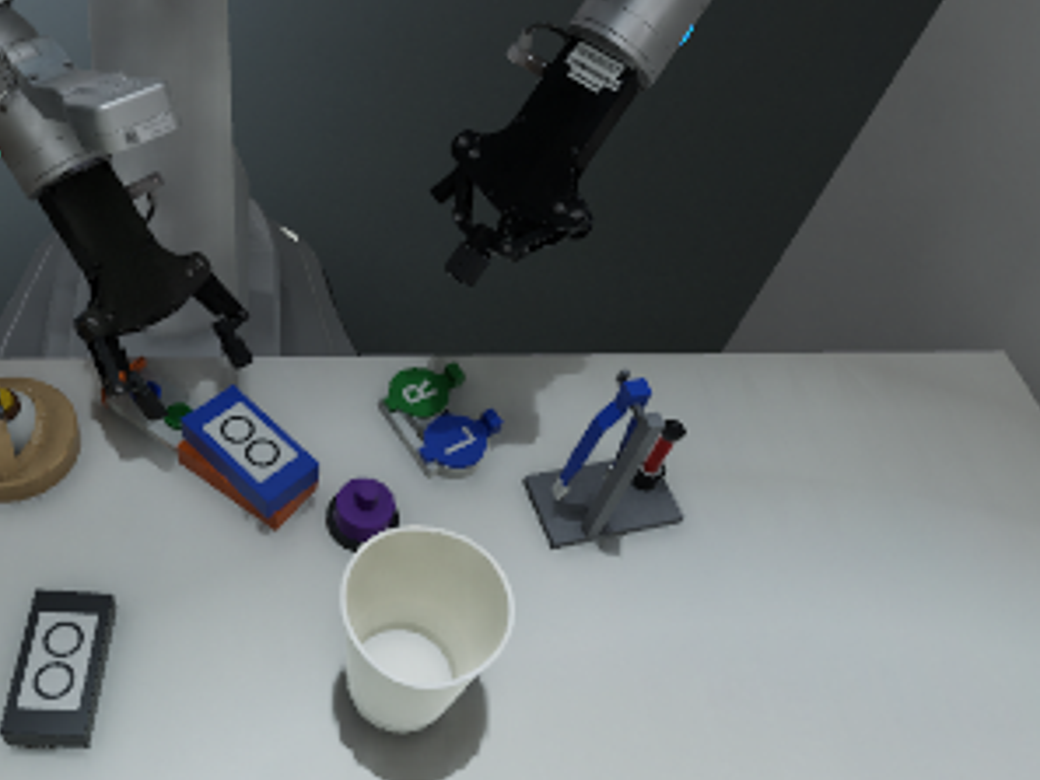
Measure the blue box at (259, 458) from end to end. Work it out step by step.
Actual size: about 8.9 cm
Endpoints: (203, 402), (297, 496)
Apparent size = sqrt((297 - 203)^2 + (496 - 402)^2) = 133 px
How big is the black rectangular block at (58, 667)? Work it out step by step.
Actual size: about 8.7 cm
Endpoints: (43, 744), (74, 591)
Apparent size = sqrt((74 - 43)^2 + (744 - 591)^2) = 156 px
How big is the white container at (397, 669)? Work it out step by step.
Actual size: about 10.3 cm
Endpoints: (419, 524), (438, 716)
Apparent size = sqrt((438 - 419)^2 + (716 - 524)^2) = 193 px
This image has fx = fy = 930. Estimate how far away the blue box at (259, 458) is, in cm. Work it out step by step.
Depth = focal length * actual size / apparent size = 930 * 8.9 / 133 = 62.2 cm
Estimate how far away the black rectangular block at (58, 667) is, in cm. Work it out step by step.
Depth = focal length * actual size / apparent size = 930 * 8.7 / 156 = 51.9 cm
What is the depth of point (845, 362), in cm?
77.0
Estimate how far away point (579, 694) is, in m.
0.57
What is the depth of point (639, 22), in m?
0.49
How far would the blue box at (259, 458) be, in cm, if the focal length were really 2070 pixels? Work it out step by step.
Depth = focal length * actual size / apparent size = 2070 * 8.9 / 133 = 138.5 cm
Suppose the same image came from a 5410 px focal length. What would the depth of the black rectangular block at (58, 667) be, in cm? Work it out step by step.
Depth = focal length * actual size / apparent size = 5410 * 8.7 / 156 = 301.7 cm
